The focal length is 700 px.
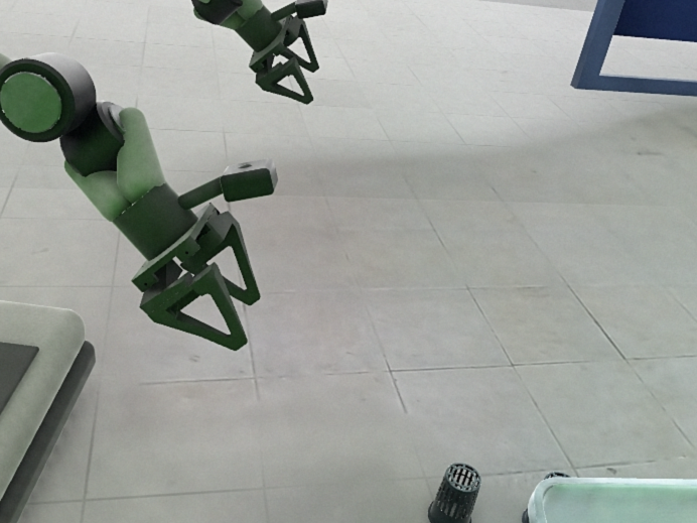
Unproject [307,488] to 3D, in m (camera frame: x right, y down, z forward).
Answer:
(-0.074, 0.411, 1.264)

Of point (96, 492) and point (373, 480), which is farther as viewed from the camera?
point (373, 480)

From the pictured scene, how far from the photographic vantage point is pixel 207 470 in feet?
4.155

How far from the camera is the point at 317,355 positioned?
61.74 inches

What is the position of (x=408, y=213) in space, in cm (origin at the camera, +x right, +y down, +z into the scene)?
(18.6, -14.9, 217.5)

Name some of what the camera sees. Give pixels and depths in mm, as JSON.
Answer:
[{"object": "dark slotted pot", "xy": [441, 521], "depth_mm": 1221}]

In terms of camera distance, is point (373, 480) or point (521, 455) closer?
point (373, 480)

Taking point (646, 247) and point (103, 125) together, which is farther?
point (646, 247)

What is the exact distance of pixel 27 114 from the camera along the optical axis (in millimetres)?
542

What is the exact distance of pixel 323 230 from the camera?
202.0cm

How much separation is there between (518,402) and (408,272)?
1.660 ft

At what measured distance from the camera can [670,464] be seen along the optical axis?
1442mm

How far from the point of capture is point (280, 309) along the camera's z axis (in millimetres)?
1685

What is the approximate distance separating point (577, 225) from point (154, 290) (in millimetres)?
1925

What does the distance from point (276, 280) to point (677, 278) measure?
1190 mm

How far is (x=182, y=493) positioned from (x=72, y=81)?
86.6 centimetres

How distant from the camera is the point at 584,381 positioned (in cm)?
162.3

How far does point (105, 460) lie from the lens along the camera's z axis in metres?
1.253
